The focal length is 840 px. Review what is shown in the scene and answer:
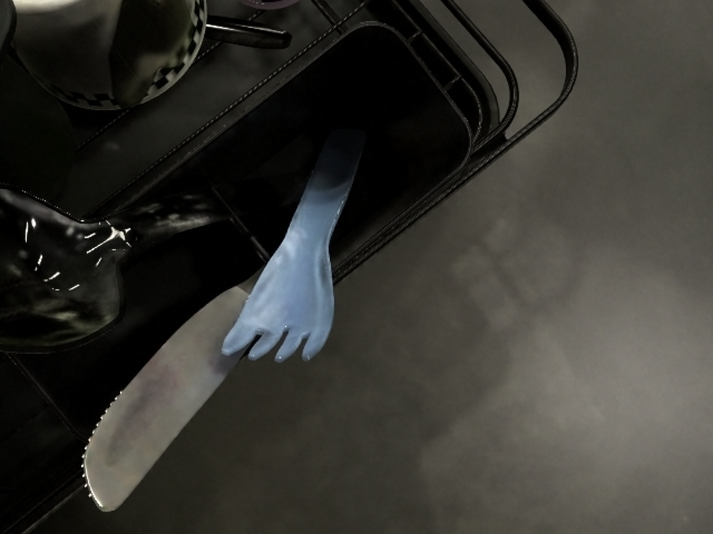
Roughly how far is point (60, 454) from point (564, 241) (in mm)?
255

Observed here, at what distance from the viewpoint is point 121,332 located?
0.354 metres

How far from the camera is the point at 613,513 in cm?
39.5

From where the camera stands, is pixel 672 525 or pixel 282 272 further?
pixel 672 525

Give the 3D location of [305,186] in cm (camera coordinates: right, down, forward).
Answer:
(-1.9, -3.1, 32.0)

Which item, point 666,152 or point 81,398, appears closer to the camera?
point 81,398

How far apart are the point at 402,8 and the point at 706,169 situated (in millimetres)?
171

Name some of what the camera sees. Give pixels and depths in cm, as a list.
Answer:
- table knife (192,384): 21.5 cm
- blue fork (294,274): 25.8 cm
- black dish rack (562,33): 29.6 cm

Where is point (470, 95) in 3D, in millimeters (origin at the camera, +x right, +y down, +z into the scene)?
(50, -76, 372)

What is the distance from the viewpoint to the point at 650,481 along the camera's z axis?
0.397 meters

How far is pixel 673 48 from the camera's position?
0.425 meters

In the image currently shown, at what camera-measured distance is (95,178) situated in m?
0.398

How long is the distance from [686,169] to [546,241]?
79mm

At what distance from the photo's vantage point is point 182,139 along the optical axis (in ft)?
1.311

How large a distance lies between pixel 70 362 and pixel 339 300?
0.150 meters

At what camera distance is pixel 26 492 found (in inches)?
14.81

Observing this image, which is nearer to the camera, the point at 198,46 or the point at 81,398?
the point at 81,398

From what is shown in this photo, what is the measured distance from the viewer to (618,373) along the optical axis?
403 millimetres
